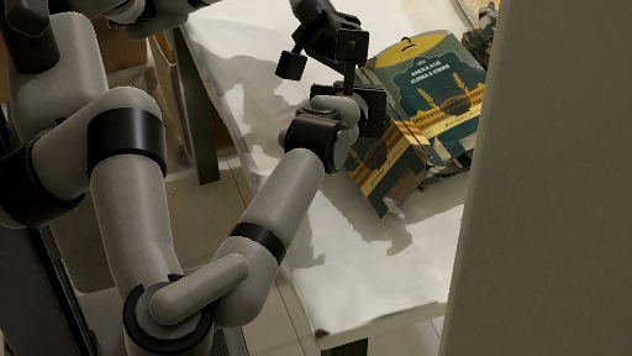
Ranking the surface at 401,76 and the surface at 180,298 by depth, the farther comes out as the surface at 401,76.
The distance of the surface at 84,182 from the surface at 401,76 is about 53.3 cm.
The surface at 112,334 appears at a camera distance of 181.0 cm.
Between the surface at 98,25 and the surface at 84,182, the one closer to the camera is the surface at 84,182.
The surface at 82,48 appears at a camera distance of 114.1 cm.
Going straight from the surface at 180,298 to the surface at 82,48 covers 43.8 cm.
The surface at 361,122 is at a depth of 115.1 cm.
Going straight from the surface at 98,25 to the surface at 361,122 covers 148.5 cm.
